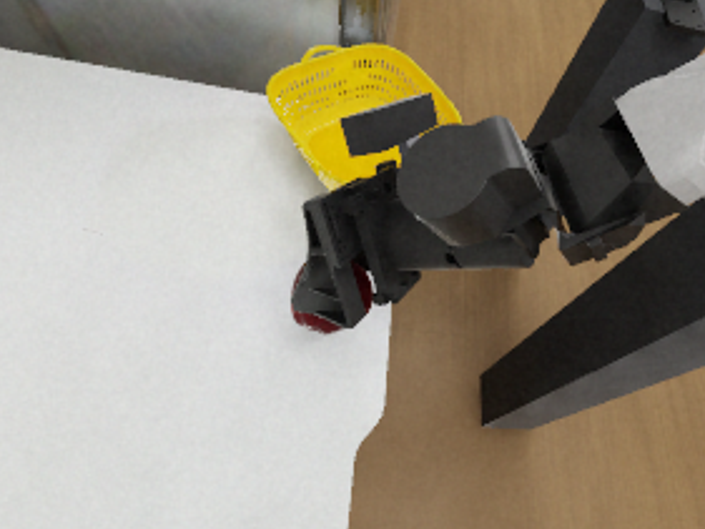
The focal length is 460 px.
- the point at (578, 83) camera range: 85.9 centimeters.
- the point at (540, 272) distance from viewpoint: 144.0 centimeters.
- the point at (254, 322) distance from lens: 50.9 centimeters.
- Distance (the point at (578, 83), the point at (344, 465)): 82.8 centimeters.
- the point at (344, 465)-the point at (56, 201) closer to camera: The point at (344, 465).
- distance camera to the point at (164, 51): 71.7 centimeters.
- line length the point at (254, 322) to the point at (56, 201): 25.5 centimeters.
